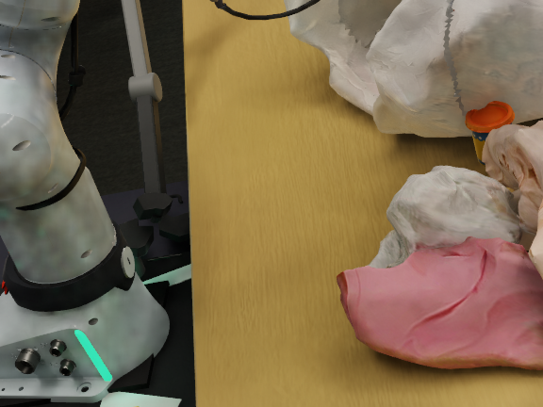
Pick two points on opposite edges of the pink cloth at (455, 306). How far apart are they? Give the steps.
Actual size ~ 11.2 cm
Endpoints: (455, 368), (456, 245)
Size in pixels = sqrt((456 - 455)**2 + (368 - 245)**2) = 123 px
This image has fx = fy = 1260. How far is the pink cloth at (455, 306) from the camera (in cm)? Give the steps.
Depth = focal length * actual size / size in pixels = 1260 * 11.2 / 123 = 114.7 cm
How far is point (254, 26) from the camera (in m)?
1.722
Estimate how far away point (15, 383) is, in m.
1.395
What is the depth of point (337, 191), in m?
1.369
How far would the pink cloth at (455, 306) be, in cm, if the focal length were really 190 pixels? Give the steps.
Depth = focal length * actual size / size in pixels = 190 * 11.2 / 123 = 17.3 cm
